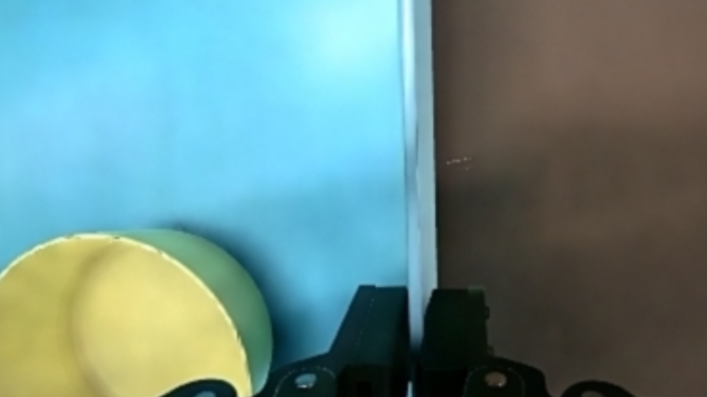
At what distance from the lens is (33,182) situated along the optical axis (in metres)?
0.289

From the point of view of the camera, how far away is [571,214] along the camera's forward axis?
0.246 meters

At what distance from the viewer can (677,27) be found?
0.706 ft

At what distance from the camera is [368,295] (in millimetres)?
168

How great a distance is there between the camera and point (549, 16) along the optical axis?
0.749ft

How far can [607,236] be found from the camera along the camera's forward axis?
9.58 inches

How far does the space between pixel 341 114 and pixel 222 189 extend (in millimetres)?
66

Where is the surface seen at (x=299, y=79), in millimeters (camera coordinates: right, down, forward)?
(-21, -53, 242)

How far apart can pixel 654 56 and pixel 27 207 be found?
0.980 feet

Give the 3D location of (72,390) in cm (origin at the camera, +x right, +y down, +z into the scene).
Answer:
(-12.4, 8.5, 29.2)

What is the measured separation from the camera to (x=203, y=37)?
0.820 feet

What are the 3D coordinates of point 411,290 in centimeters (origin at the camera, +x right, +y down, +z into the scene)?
(1.6, 2.2, 14.2)

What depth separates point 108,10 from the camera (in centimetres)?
25.9

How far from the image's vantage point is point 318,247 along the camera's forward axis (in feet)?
0.846
